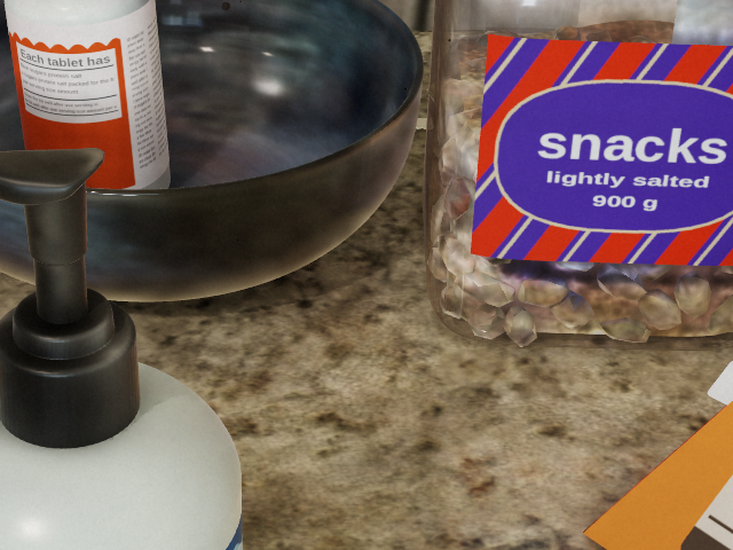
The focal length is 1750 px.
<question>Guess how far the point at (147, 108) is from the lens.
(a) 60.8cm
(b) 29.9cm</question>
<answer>(a) 60.8cm</answer>
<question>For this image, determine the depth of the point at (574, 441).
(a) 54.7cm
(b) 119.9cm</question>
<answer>(a) 54.7cm</answer>
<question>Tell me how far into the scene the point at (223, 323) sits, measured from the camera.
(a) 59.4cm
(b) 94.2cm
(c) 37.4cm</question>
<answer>(a) 59.4cm</answer>
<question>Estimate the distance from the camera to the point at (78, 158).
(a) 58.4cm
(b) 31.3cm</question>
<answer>(b) 31.3cm</answer>
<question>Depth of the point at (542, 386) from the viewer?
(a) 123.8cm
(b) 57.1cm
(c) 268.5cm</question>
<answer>(b) 57.1cm</answer>
